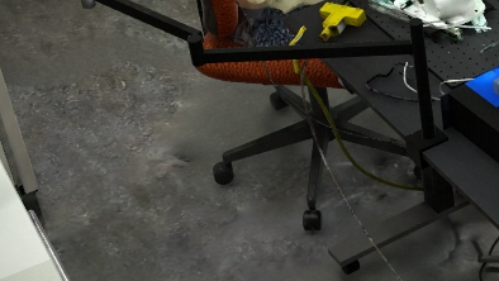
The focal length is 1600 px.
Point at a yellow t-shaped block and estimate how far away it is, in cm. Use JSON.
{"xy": [337, 13], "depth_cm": 367.9}
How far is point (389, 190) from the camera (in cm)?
436.0
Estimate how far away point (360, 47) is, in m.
3.181
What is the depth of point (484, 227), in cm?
419.0
